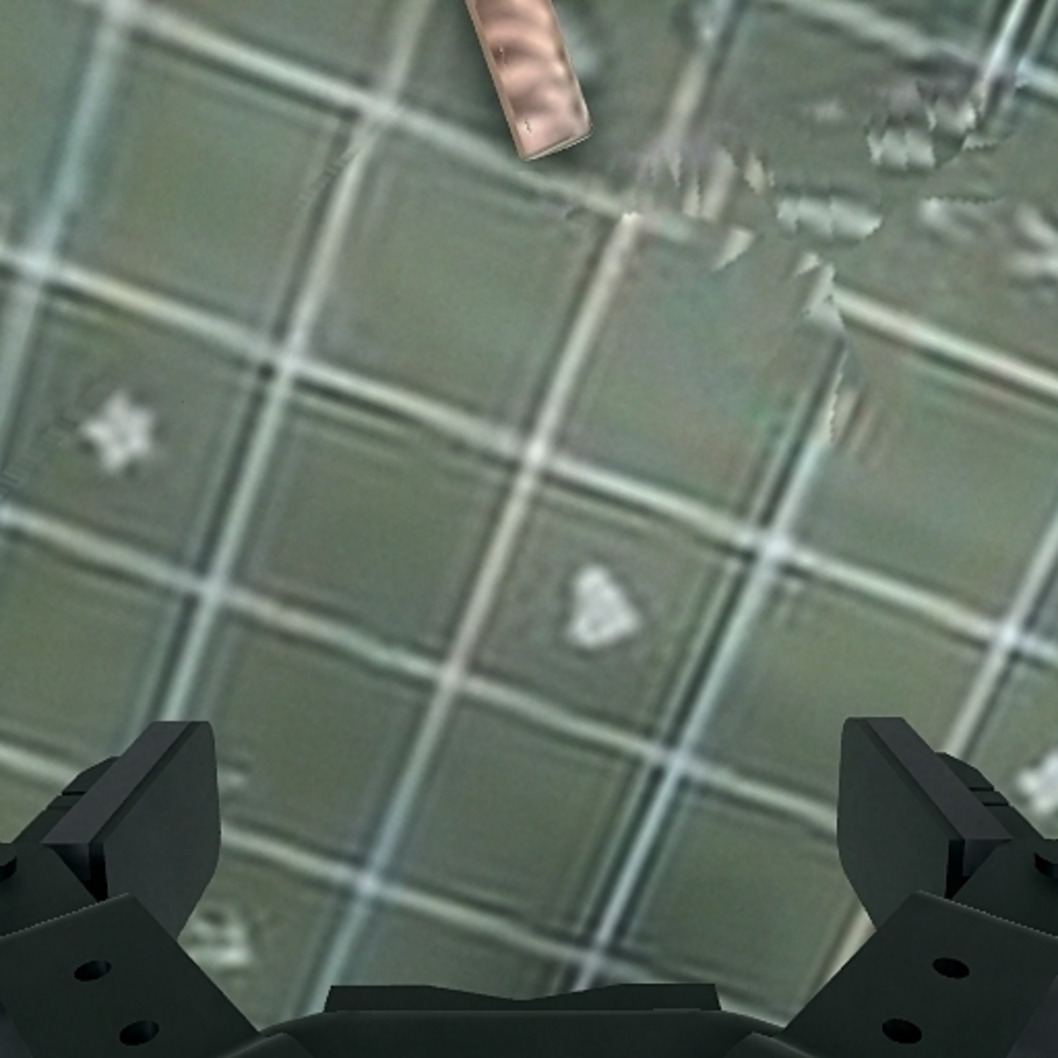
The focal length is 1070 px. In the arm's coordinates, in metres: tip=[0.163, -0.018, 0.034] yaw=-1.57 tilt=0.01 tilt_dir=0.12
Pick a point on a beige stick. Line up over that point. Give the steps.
Beige stick: pixel (532, 87)
Where the gripper would land: (529, 640)
Offset right in the picture: about 0.001 m
Offset up in the picture: about 0.101 m
Picture right, in the arm's axes = (cos(yaw), sin(yaw)) = (cos(-1.57), sin(-1.57)) = (0.001, -1.000)
Picture up, in the arm's axes = (-sin(yaw), cos(yaw)) = (1.000, 0.001)
Move = offset right * picture right + offset up * picture up = 0.001 * (0.001, -1.000) + 0.101 * (1.000, 0.001) = (0.101, -0.001) m
New position = tip + move = (0.163, -0.018) + (0.101, -0.001) = (0.264, -0.019) m
Distance to move = sqrt(0.101^2 + (-0.001)^2) = 0.101 m
Already lined up (within 0.02 m)? 0.101 >= 0.02, so no
